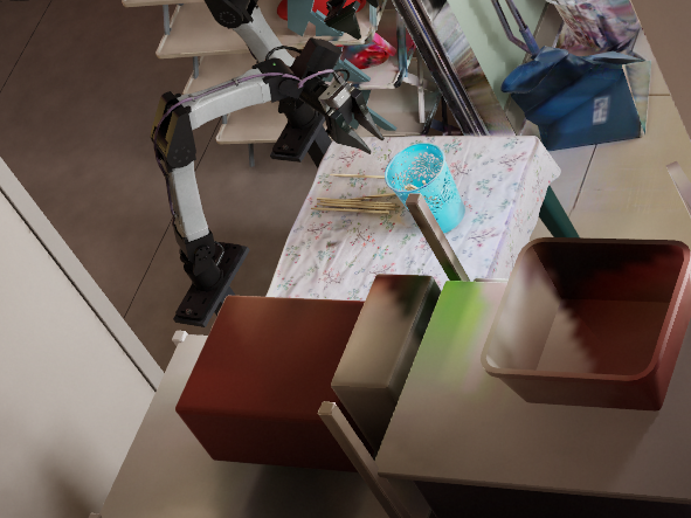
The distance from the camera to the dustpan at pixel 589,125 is 5.17 m.
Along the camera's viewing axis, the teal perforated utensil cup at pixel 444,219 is 4.50 m out.
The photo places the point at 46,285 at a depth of 3.72 m.
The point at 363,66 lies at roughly 5.09 m from the camera.
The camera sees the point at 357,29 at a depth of 4.53 m.
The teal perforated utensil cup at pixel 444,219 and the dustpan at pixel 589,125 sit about 0.80 m from each other.
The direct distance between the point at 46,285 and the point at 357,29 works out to 1.09 m.
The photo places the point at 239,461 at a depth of 3.28 m.
